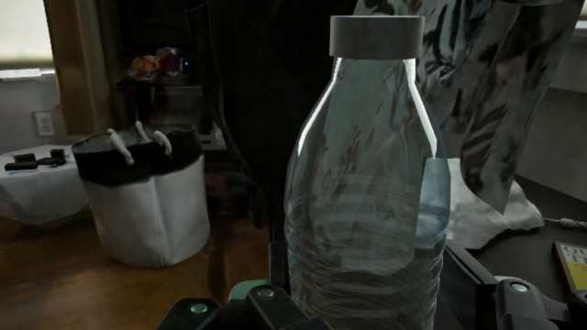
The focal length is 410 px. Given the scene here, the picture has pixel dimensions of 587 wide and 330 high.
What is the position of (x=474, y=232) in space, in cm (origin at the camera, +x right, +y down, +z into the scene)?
(29.0, 10.8, 65.5)

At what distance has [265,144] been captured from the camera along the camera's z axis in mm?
551

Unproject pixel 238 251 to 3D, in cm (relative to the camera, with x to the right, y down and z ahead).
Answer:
(-19.6, 31.1, 146.6)

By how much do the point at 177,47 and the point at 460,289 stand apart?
168.4 cm

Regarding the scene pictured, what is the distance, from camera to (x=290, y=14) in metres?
0.483

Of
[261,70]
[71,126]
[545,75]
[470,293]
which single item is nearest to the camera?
[470,293]

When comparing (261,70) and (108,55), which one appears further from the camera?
(108,55)

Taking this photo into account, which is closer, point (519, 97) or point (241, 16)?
point (519, 97)

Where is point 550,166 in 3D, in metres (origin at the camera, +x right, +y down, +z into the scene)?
(0.815, 0.004, 1.296)

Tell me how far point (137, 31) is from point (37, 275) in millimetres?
965

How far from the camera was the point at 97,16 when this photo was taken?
169.5cm

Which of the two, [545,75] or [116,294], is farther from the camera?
[116,294]

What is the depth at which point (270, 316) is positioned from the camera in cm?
10.4

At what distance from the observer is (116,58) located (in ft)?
5.619

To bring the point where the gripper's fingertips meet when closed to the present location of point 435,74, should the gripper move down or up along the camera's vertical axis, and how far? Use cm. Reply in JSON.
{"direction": "up", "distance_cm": 10.7}

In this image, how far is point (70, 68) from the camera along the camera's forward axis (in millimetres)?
1707

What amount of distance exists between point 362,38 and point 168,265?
137.3cm

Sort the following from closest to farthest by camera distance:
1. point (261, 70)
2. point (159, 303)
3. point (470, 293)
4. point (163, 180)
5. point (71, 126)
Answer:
1. point (470, 293)
2. point (261, 70)
3. point (159, 303)
4. point (163, 180)
5. point (71, 126)

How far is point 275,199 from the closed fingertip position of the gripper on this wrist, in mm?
405

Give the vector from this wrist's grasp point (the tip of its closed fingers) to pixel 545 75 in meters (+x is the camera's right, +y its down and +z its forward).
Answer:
(0.175, -0.109, 0.158)

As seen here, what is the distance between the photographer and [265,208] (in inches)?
22.52

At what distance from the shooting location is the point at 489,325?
0.125m

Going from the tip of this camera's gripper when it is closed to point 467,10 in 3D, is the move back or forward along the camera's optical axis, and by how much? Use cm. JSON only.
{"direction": "forward", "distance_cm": 12.6}

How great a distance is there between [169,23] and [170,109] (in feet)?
1.119

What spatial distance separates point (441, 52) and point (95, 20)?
1726 mm

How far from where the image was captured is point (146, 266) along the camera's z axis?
136.6cm

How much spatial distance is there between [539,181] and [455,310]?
4.614ft
